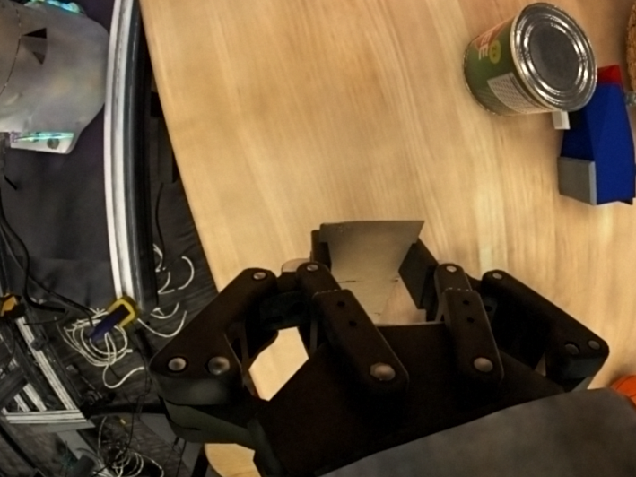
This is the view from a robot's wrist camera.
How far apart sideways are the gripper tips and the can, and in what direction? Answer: 0.100 meters to the right
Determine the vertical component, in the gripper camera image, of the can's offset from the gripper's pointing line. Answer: 0.103 meters up
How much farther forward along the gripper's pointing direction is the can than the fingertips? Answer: 0.019 meters
